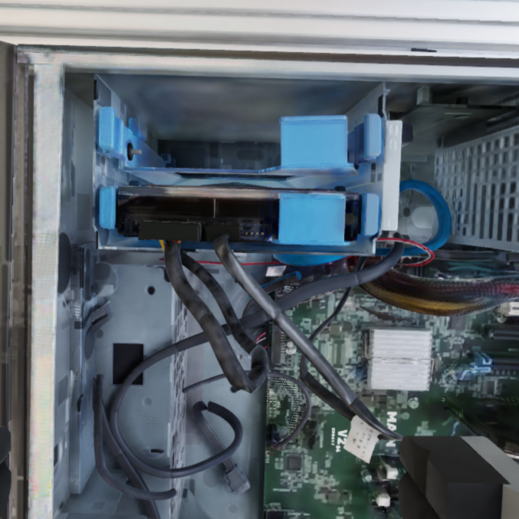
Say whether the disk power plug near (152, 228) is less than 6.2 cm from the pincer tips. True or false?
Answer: false
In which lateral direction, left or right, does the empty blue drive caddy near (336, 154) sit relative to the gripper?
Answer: right
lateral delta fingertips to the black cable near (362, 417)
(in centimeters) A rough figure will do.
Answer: 5 cm right
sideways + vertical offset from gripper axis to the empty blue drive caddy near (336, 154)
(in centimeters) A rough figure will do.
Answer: 5 cm right, 7 cm up
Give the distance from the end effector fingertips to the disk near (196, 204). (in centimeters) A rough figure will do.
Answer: 11 cm
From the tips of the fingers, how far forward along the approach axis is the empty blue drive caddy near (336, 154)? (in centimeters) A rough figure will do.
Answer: 9 cm
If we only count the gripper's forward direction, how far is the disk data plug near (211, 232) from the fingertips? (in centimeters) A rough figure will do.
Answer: 8 cm
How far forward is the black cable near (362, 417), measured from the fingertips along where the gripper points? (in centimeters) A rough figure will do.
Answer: 7 cm
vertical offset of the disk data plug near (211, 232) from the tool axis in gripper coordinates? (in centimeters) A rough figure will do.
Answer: 4 cm up
